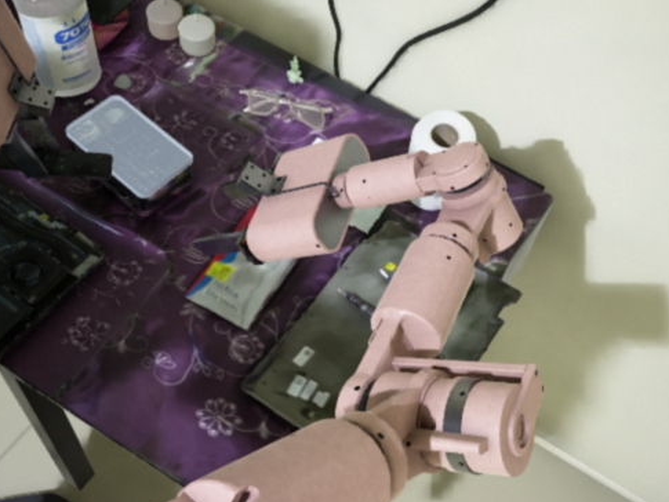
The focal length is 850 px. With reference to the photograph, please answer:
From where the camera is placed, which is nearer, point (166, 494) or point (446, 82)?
point (446, 82)

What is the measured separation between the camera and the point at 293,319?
1.05 meters

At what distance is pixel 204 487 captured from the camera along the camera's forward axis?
44.8 cm

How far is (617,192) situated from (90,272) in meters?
0.71

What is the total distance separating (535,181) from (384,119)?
239 millimetres

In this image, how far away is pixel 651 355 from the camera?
4.497 feet

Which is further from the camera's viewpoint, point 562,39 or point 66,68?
point 66,68

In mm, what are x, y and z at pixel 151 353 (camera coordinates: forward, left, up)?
(1013, 219, -123)

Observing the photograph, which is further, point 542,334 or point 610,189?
point 542,334

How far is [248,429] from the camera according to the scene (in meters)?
0.97

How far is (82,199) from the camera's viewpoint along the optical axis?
1127mm

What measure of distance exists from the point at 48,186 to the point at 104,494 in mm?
773

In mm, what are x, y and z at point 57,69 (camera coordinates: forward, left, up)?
(1166, 381, 249)

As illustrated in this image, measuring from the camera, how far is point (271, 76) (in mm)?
1273

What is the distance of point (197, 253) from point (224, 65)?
337 millimetres

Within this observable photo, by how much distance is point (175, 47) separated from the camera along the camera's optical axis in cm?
129.1

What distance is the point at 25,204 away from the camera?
1.10 meters
